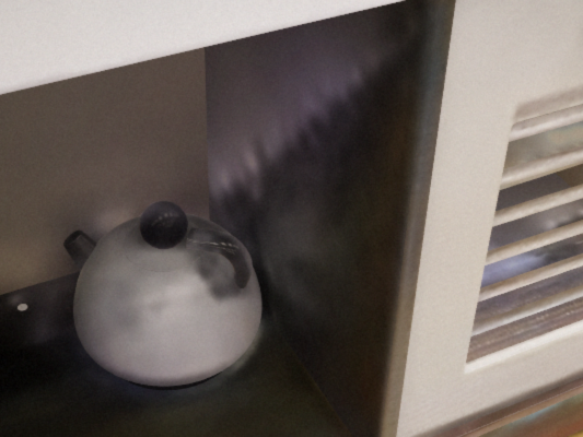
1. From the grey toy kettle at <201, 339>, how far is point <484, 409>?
19.8 centimetres
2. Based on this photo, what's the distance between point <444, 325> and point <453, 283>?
3.4 centimetres
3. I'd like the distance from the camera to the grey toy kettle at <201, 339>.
73.0 centimetres
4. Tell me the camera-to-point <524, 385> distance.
75.8 centimetres
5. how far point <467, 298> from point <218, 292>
16.8 centimetres
